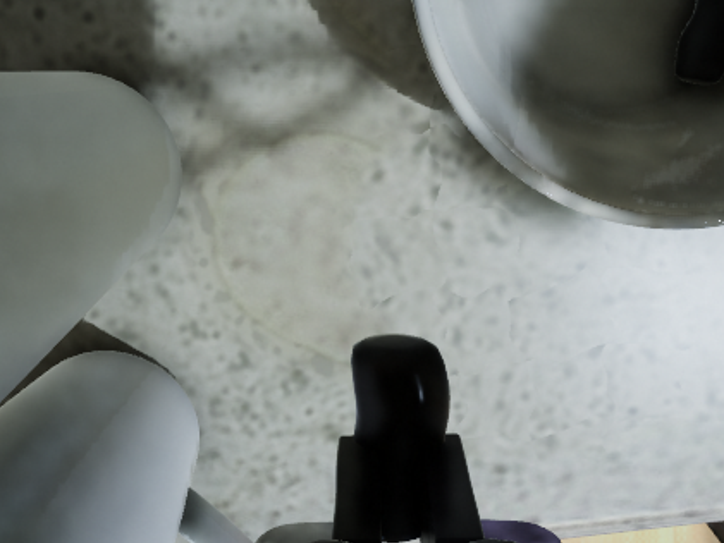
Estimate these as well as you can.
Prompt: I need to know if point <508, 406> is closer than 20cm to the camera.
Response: no

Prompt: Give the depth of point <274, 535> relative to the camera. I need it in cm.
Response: Roughly 12.4cm.

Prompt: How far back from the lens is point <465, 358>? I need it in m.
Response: Roughly 0.334m.

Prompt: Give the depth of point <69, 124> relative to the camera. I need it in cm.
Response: Looks like 21.1cm.

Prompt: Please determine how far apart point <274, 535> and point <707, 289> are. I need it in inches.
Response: approx 10.0in

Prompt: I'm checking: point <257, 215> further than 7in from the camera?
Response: yes

